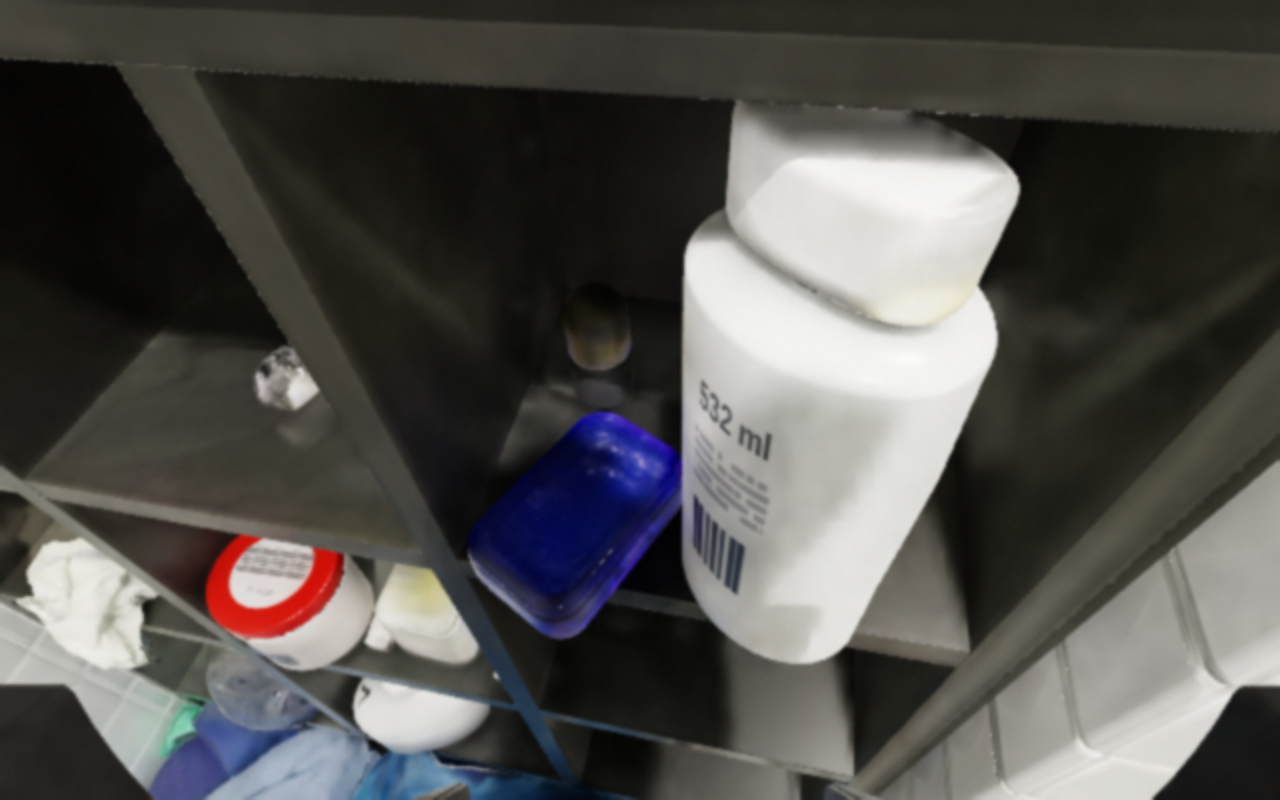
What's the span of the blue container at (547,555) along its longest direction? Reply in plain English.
Looks like 10.2 cm.
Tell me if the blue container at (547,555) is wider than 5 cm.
yes
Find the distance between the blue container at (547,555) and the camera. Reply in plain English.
I'd estimate 29.3 cm.
